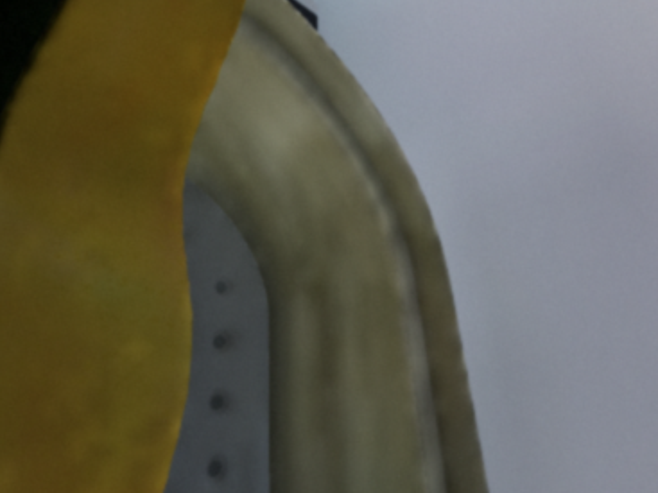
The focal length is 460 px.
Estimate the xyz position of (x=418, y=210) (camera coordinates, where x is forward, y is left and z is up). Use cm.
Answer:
(15.8, -3.3, 1.3)

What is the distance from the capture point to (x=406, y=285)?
15.3cm

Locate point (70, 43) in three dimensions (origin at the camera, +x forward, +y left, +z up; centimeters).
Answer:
(7.0, 3.4, 2.9)

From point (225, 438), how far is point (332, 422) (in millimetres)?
32

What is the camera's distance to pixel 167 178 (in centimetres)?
7.8

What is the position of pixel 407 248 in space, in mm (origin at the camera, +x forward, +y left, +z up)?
(160, -29, 0)

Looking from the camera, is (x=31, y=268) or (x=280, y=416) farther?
(x=280, y=416)

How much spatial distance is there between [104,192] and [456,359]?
11.0cm

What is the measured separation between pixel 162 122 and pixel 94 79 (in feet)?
0.033

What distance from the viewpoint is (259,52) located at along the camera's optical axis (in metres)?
0.141

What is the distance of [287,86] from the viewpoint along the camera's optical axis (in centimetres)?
14.7

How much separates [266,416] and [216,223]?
0.060 m

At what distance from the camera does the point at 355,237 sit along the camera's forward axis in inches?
6.40

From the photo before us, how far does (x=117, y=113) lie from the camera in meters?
0.075

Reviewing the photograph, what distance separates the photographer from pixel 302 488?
155 mm

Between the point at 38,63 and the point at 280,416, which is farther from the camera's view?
the point at 280,416

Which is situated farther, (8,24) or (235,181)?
(235,181)

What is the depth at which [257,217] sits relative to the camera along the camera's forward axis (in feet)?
0.565

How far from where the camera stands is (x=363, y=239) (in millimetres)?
161

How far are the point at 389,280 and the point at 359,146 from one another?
47 mm
